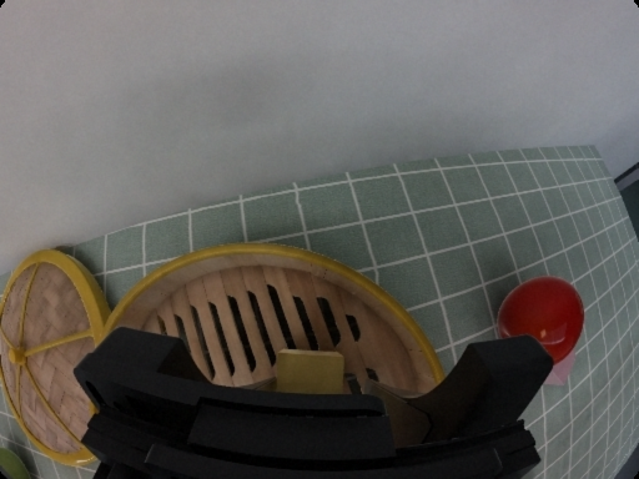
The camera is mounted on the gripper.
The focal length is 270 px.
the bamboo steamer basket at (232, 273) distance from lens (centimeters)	17.5
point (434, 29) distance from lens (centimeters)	10.7
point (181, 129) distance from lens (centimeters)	13.5
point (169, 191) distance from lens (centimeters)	18.5
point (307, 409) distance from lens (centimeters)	3.4
